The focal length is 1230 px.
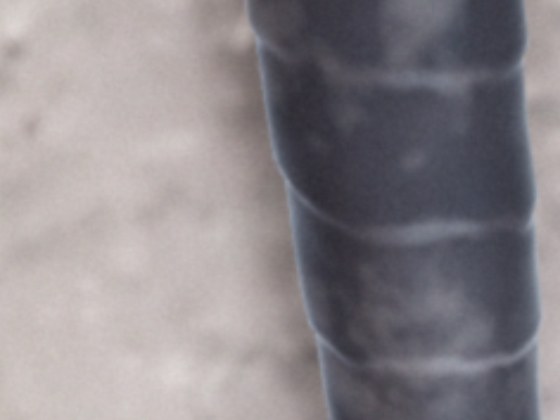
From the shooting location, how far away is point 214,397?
188 millimetres

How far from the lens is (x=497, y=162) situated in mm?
144

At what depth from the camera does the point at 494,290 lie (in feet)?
0.490

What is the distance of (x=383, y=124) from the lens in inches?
5.42

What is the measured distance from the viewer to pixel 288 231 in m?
0.176

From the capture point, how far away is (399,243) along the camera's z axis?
5.68 inches

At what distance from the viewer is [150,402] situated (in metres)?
0.187

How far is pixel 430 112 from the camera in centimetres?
13.8

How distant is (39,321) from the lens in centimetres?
18.0
